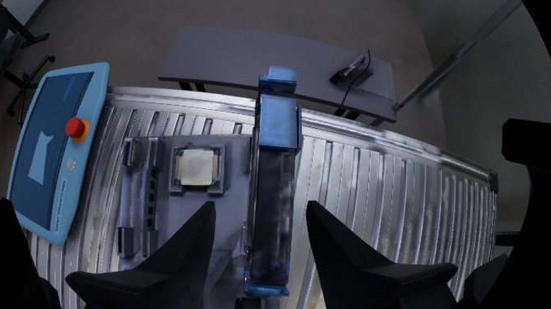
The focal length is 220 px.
Grasp planning: width of the cpu chip at x=185, y=166? Report lengths in centimetres.

roughly 5.4 centimeters

From this vantage point, how far off is the ram stick at x=150, y=176? Report lengths in centimetres.

roughly 24.0 centimeters

Planning a pinch grasp on the hard drive at x=282, y=151: how wide is it? Report lengths in centimetres.

roughly 2.1 centimeters

depth check: the cpu chip at x=185, y=166 vs the cylinder at x=350, y=66, which is farther

the cylinder

